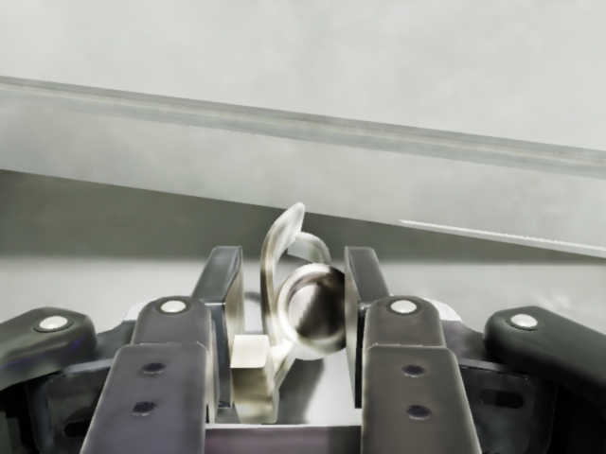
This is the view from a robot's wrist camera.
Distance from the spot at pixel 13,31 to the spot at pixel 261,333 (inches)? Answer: 4 inches.
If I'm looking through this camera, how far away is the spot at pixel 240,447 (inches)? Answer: 3 inches.
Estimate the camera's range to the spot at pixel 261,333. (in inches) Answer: 7 inches.
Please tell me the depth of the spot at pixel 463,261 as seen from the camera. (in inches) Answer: 8 inches.
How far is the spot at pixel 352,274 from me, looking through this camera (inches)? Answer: 5 inches.
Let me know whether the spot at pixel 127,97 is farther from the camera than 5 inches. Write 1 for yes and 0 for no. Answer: 1
